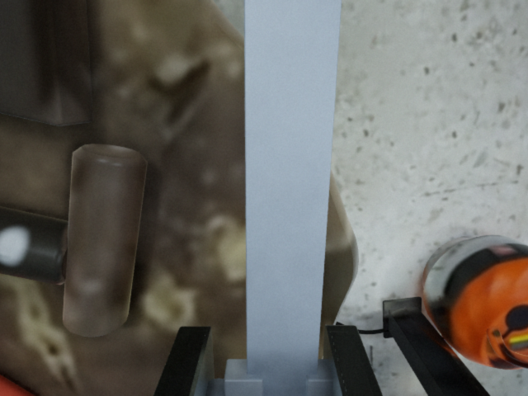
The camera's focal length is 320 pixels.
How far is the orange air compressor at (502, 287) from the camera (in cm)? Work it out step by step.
Real span ≈ 18.9 cm
Opposite edges: (502, 235), (502, 368)
Apparent span = 368 - 235 = 133 px
Depth = focal length * real span / apparent span = 320 * 18.9 / 133 = 45.5 cm
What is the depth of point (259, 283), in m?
0.07
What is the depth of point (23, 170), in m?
0.11
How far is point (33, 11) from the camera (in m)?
0.08
